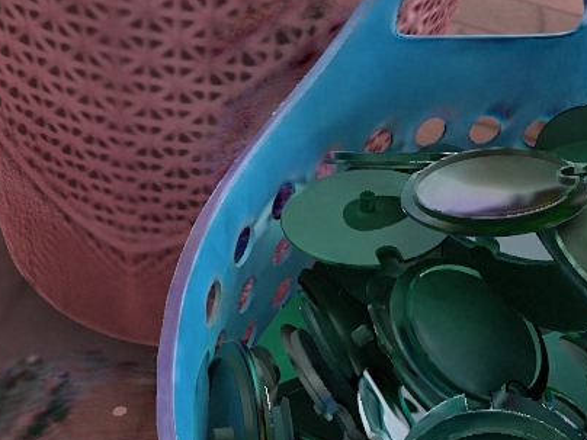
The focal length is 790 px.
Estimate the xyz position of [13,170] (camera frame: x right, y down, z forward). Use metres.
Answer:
(-0.180, -0.032, 0.524)

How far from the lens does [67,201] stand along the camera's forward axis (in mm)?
514

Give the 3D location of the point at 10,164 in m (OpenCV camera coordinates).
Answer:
(-0.181, -0.036, 0.521)

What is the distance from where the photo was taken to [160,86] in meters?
0.420

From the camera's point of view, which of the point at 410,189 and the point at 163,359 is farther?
the point at 410,189

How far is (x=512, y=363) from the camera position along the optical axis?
1.092ft

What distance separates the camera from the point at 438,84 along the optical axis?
1.387 feet

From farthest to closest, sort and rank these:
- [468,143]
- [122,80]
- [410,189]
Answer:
[468,143] > [122,80] > [410,189]

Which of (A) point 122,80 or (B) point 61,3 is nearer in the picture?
(B) point 61,3

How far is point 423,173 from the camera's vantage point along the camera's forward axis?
0.335 m

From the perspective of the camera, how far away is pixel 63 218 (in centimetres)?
53.1

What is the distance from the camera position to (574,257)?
0.928ft

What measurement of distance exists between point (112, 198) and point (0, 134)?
0.080 m

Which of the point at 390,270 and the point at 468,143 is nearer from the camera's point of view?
the point at 390,270

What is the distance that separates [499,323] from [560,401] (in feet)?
0.260

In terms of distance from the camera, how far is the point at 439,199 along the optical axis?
31.8cm

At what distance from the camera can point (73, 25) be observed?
399 mm

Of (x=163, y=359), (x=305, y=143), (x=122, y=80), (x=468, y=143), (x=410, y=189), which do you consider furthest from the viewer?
(x=468, y=143)

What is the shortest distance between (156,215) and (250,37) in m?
0.152

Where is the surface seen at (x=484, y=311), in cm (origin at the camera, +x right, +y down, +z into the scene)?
(8.5, 4.0, 34.7)

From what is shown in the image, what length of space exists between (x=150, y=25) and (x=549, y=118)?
23.2 centimetres

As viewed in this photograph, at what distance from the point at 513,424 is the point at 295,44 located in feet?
0.758

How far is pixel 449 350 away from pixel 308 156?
0.122 m
